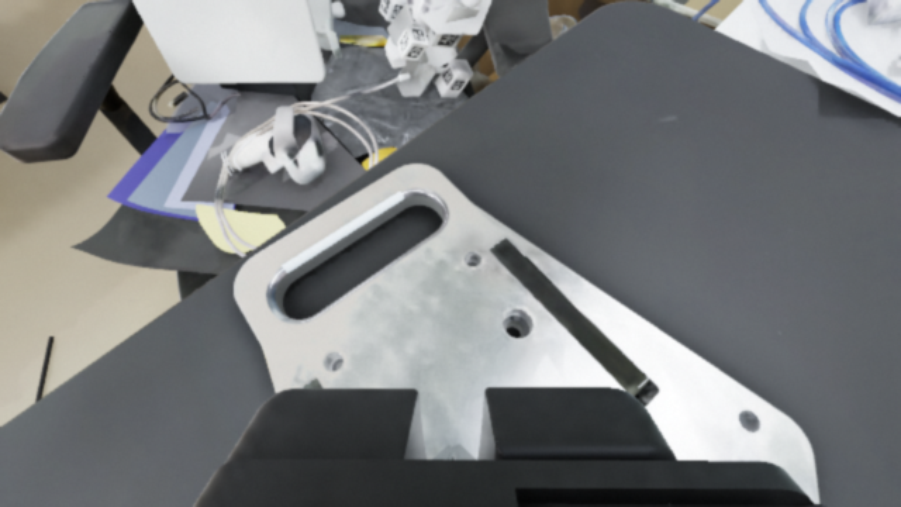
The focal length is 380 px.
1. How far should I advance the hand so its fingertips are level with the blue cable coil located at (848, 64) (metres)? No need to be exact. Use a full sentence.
Projected onto the approach axis, the distance from the fingertips to the blue cable coil located at (848, 64) comes to 0.23 m.
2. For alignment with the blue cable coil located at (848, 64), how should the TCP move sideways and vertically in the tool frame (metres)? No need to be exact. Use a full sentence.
You point straight at the blue cable coil located at (848, 64) after moving 0.31 m right and 0.15 m up.
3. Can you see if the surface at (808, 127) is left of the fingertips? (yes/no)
no
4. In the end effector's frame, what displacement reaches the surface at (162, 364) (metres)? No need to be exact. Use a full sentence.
Expressed in the hand's own frame, the displacement to the surface at (162, 364) is 0.14 m left, 0.01 m up and 0.05 m forward.
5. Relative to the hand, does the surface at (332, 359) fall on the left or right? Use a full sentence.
Relative to my fingers, the surface at (332, 359) is on my left.
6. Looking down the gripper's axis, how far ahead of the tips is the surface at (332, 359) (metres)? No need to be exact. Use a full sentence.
To be level with the surface at (332, 359), the gripper must still advance 0.04 m.
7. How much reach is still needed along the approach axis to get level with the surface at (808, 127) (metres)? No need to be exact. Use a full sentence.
Depth-wise, along the approach, the surface at (808, 127) lies in front of the fingers by 0.17 m.
